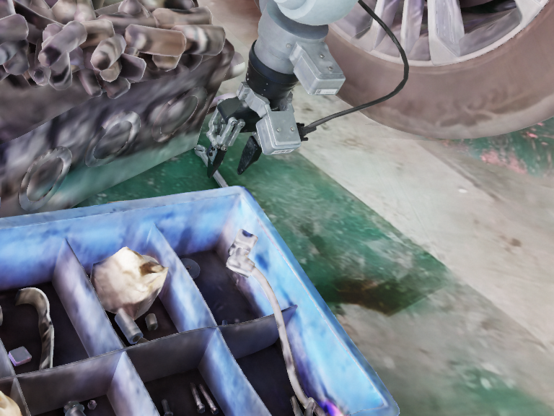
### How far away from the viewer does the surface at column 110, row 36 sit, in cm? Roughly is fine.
90 cm.

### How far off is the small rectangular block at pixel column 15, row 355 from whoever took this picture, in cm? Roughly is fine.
82 cm.

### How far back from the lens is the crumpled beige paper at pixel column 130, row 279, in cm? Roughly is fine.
88 cm.

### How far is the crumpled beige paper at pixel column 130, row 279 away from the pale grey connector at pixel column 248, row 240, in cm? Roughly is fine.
13 cm.

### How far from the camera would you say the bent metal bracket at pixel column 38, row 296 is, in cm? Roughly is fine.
87 cm.

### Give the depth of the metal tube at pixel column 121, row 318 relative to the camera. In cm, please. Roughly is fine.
88 cm.

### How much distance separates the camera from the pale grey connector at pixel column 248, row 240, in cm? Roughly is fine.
91 cm.

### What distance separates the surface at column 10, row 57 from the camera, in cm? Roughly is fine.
81 cm.

